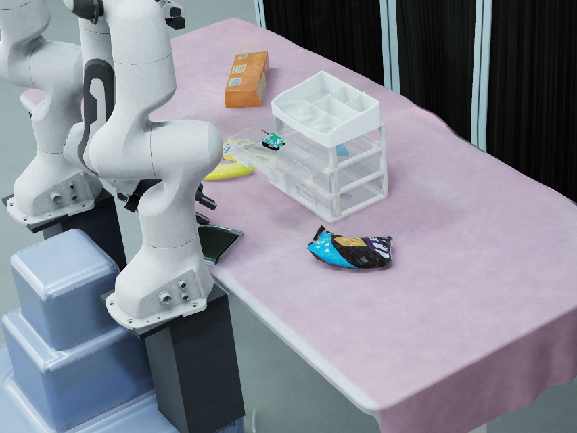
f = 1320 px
* **the orange food box at pixel (242, 80) distance from the point at (394, 129):** 0.4 metres.
* **camera range gap the orange food box at pixel (242, 80) over the white storage cabinet at pixel (297, 170):** 0.6 metres.
* **measured depth of the point at (393, 308):** 2.6 metres.
* **camera depth of the point at (45, 77):** 2.8 metres.
* **measured distance the white storage cabinet at pixel (297, 170) to the point at (81, 315):** 0.6 metres.
* **the point at (238, 168) depth:** 3.1 metres.
* **depth at the point at (81, 315):** 2.8 metres.
